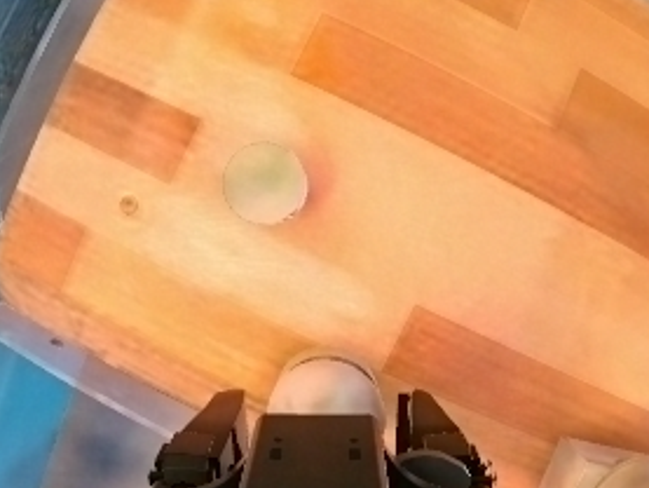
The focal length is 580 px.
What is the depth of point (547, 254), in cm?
22.4
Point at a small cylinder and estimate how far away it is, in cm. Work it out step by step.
Pixel: (265, 165)
Edges: (264, 141), (264, 225)
Size in pixels = 225 - 141 = 84 px
Actual size ~ 2.8 cm
Distance = focal length * actual size / size in pixels = 580 * 2.8 / 84 = 19.3 cm
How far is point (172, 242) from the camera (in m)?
0.223
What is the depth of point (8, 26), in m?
0.257
